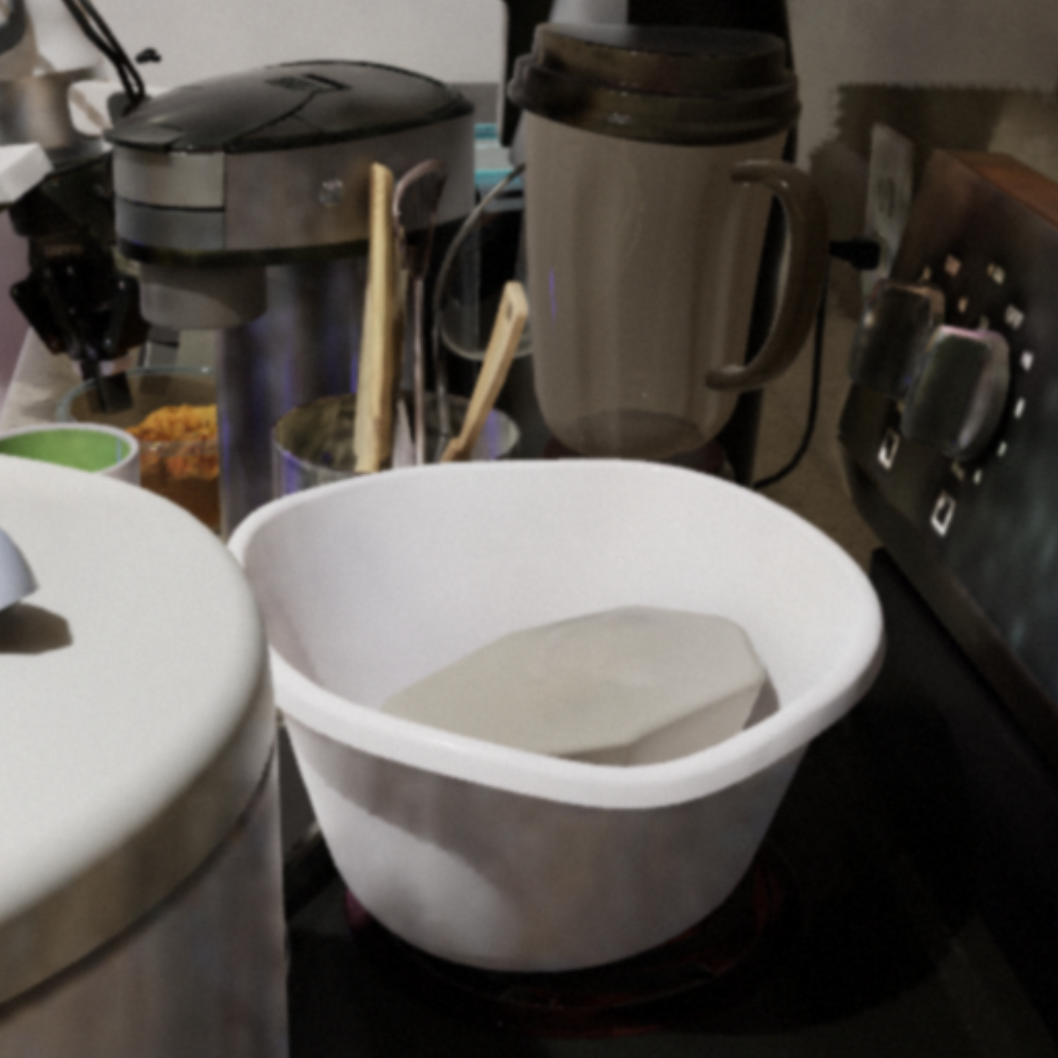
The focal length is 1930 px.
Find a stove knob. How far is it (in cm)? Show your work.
Pixel: (966, 364)
Edge pixels: (939, 449), (979, 329)
Size in the image = √((979 - 939)² + (449 - 329)²) = 126 px
Real size ≈ 5.0 cm
Distance = focal length · real size / size in the image = 1930 · 5.0 / 126 = 76.6 cm
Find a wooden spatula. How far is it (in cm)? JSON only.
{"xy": [485, 397], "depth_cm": 88.0}
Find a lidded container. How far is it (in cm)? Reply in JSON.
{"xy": [675, 192], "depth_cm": 90.6}
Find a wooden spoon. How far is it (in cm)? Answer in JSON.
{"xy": [376, 413], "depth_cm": 97.2}
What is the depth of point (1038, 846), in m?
0.738
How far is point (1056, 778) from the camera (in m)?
0.732
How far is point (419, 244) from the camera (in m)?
1.021
